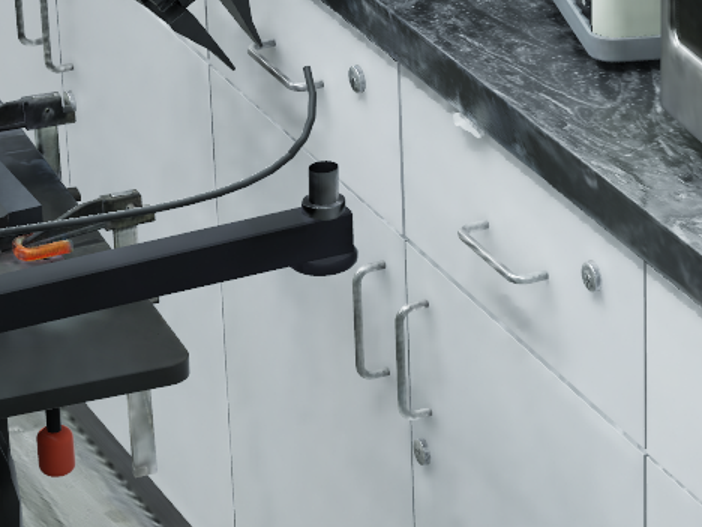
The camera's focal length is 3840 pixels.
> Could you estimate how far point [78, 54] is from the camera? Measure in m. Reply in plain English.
Estimated at 3.86 m.
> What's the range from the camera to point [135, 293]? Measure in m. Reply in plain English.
2.14 m or so.
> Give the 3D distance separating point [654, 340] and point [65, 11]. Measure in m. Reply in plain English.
Close to 1.24 m.
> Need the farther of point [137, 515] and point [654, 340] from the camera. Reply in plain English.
Probably point [137, 515].
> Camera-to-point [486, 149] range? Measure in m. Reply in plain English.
Close to 2.99 m.
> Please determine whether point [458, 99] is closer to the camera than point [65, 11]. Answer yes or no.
Yes
